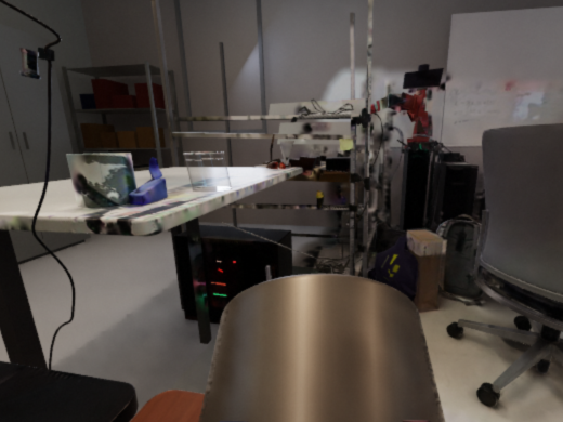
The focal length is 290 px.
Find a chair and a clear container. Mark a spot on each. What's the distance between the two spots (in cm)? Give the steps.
Chair: at (549, 222), depth ≈ 92.4 cm
Clear container: at (206, 172), depth ≈ 75.7 cm
Gap in the image plane ≈ 103.0 cm
Depth gap = 92.4 - 75.7 = 16.7 cm
Straight-line distance = sqrt(gap in the image plane^2 + depth gap^2) = sqrt(103.0^2 + 16.7^2) = 104.3 cm
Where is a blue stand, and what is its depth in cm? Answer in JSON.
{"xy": [154, 194], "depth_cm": 63.3}
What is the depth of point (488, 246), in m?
1.164
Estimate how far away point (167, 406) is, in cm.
20.2
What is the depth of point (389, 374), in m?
0.086
